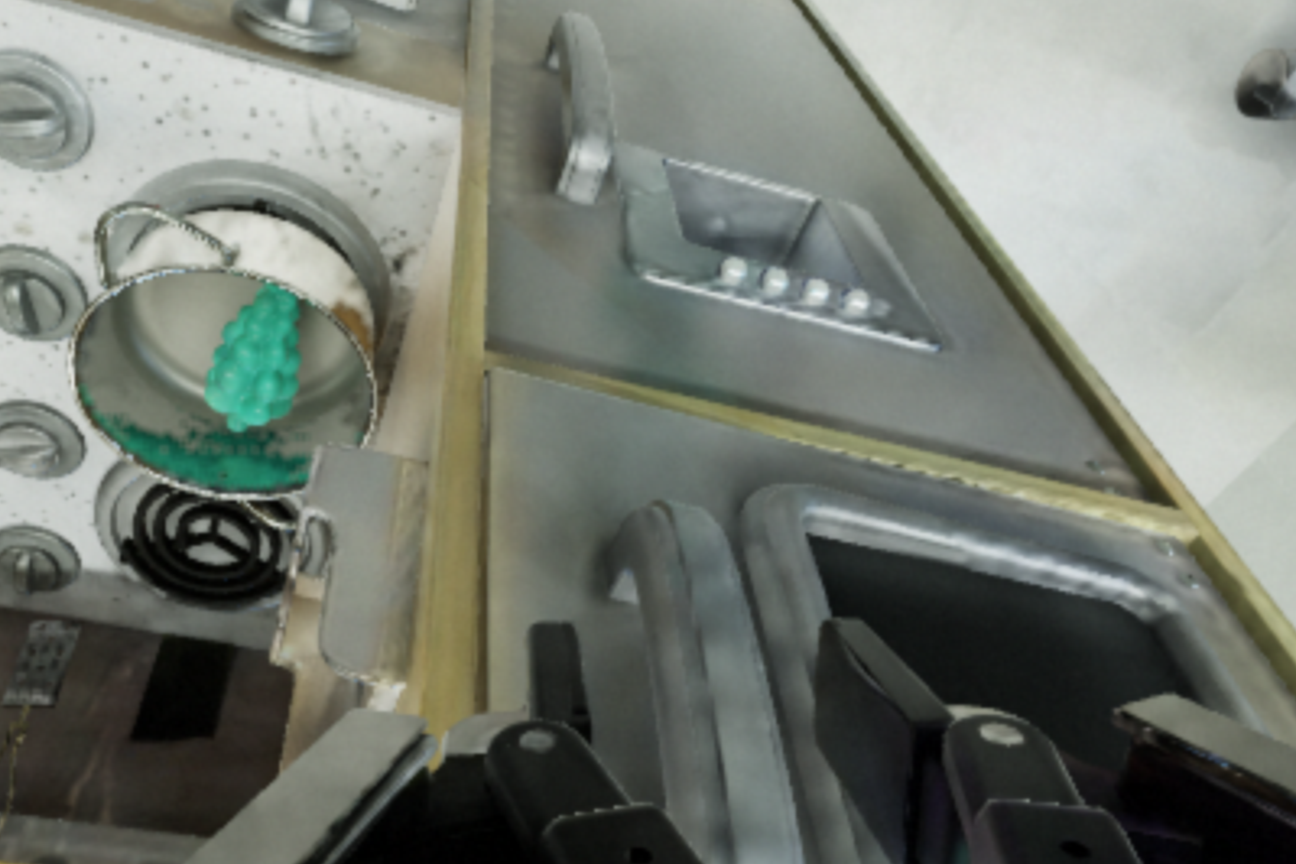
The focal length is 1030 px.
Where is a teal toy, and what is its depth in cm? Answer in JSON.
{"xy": [258, 332], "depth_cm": 45.5}
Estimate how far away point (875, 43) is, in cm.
99.6
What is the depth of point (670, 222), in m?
0.43
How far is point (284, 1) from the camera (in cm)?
46.6
